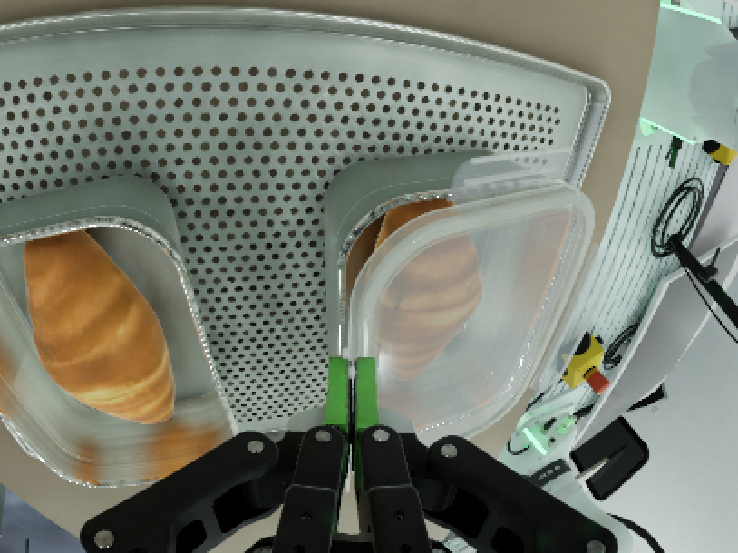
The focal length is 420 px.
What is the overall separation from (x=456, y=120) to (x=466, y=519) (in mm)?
185

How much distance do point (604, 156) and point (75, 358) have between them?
0.35 m

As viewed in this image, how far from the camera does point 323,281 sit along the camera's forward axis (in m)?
0.25

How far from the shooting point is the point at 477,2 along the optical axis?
0.564 feet

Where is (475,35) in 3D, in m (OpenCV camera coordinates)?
(0.056, -0.121, 0.183)

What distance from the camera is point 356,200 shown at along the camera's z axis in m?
0.17

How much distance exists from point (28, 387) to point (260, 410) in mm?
170

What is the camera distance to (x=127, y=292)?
0.18 meters

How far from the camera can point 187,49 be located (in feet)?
0.47

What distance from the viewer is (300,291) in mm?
242

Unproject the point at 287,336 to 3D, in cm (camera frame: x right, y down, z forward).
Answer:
(-5.2, 3.9, 26.5)

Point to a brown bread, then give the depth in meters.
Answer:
(82, 303), 0.156 meters

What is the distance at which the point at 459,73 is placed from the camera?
0.19m

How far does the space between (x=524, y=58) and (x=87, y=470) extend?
0.36 metres

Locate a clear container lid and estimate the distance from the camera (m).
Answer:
(497, 291), 0.182 m

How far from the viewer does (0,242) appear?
4.09 inches

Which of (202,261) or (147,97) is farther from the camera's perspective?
(202,261)

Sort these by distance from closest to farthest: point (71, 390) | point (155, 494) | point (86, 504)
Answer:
point (155, 494) → point (71, 390) → point (86, 504)

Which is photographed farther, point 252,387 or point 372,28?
point 252,387
